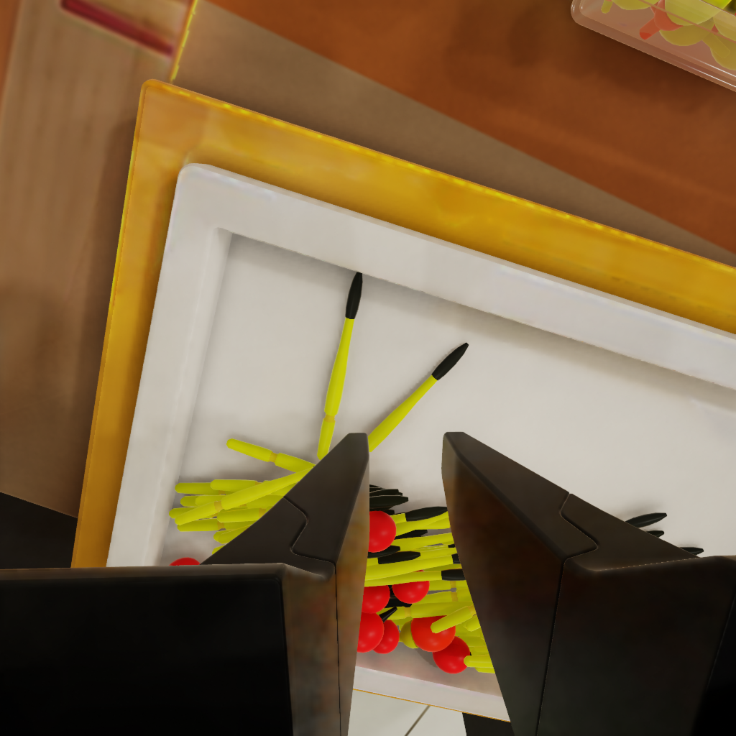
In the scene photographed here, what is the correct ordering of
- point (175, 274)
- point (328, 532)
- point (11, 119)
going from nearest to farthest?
point (328, 532) < point (175, 274) < point (11, 119)

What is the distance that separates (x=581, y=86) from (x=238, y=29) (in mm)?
97

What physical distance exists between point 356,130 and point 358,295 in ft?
0.161

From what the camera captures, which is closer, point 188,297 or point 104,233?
point 188,297

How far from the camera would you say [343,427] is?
0.159 m

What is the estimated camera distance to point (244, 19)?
0.138 metres

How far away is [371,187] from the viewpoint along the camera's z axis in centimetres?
12.9

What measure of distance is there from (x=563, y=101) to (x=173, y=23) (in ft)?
0.361

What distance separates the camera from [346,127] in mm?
148

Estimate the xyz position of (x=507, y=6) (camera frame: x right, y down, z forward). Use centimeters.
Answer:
(3.8, -9.8, 13.9)

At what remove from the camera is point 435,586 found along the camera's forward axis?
0.579ft

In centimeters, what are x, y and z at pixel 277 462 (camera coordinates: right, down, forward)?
(-2.8, 2.9, 15.8)

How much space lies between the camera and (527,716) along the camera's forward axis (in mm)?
69

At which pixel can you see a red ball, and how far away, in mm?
(404,594), 167 mm

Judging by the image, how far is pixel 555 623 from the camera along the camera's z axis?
60 millimetres

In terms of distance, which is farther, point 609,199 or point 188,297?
point 609,199

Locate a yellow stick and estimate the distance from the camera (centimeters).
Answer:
[337, 372], 14.9 centimeters

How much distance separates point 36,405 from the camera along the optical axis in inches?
6.95

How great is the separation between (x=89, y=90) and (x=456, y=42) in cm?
10.3
